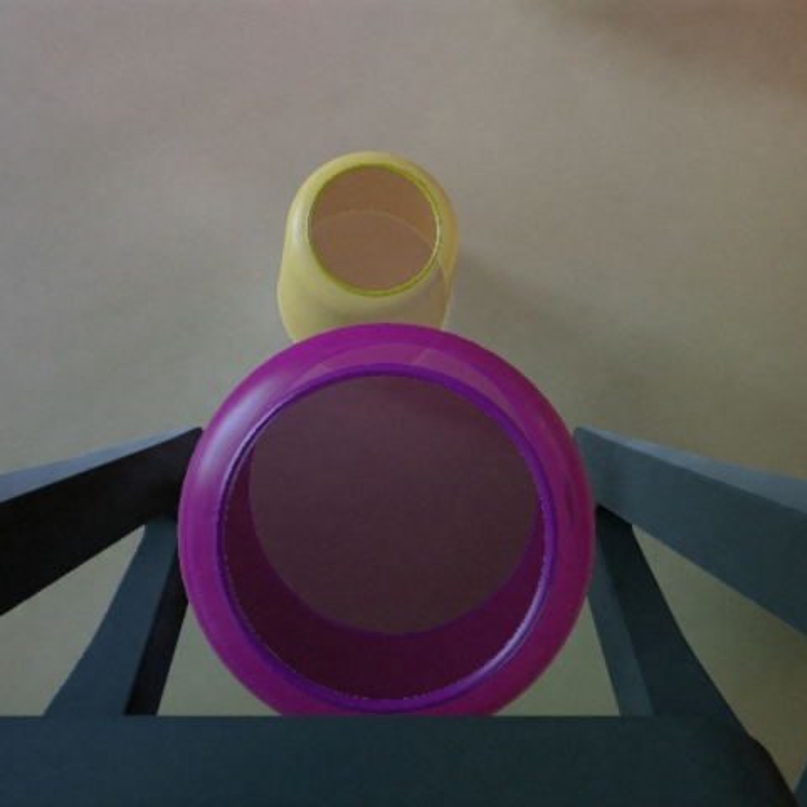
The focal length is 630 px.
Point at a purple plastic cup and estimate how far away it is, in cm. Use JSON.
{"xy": [461, 550], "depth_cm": 8.0}
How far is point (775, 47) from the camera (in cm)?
31.0
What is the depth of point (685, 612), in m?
0.286
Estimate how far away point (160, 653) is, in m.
0.087
